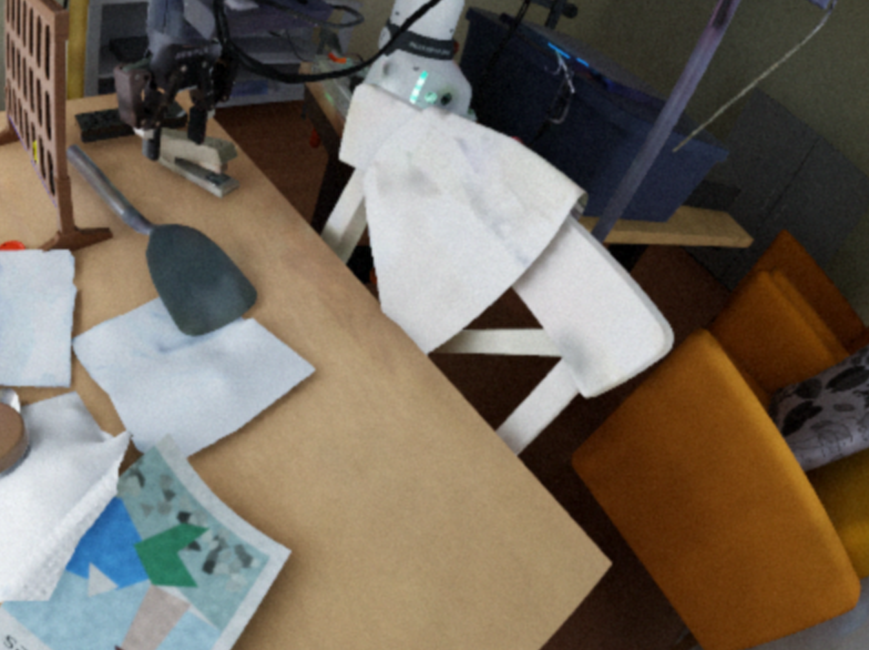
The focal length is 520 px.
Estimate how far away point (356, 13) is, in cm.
43.3
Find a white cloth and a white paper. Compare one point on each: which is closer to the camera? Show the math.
White cloth: pixel (463, 252), depth ≈ 49.2 cm
White paper: pixel (204, 397), depth ≈ 38.9 cm
Comparison: 38.9 < 49.2
Closer to the camera: white paper
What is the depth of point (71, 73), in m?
1.443
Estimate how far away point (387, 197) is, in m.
0.530
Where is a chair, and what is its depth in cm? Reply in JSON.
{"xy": [562, 281], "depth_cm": 45.9}
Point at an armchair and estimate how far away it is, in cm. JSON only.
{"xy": [791, 554], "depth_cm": 62.3}
